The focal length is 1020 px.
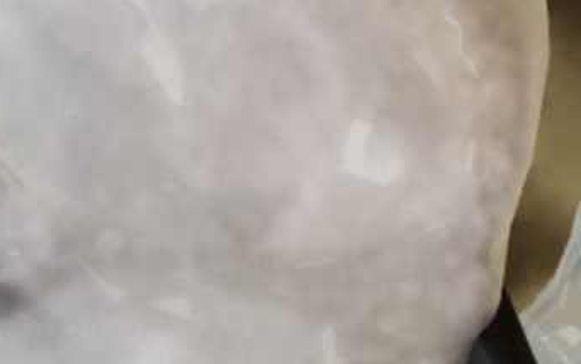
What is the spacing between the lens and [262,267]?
147mm

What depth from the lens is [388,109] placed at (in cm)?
12.4

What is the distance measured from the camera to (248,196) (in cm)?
13.8

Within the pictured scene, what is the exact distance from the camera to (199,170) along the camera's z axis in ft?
0.447

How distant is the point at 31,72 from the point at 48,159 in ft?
0.054

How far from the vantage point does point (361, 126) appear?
0.127m

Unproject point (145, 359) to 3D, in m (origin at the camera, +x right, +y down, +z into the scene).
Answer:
(-0.024, 0.030, 0.169)

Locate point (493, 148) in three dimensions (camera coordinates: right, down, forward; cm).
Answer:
(2.4, -0.4, 12.2)

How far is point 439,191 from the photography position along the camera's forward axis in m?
0.128

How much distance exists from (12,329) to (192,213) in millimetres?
54

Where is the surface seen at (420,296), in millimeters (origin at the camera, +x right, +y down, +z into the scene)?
(18, 16, 145)

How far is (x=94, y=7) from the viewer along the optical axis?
4.96 inches

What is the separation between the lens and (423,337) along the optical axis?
0.502 feet

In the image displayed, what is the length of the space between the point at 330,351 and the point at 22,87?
0.060 m

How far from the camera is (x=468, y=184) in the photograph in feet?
0.413

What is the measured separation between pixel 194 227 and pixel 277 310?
19mm
